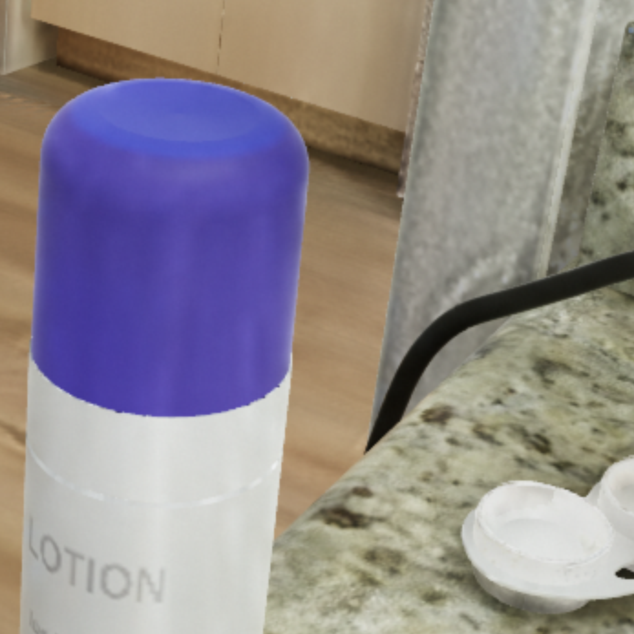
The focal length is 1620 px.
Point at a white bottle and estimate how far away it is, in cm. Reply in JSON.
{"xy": [106, 547], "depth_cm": 21.8}
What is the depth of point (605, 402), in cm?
40.2
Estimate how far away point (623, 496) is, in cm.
34.7
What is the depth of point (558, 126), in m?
0.46
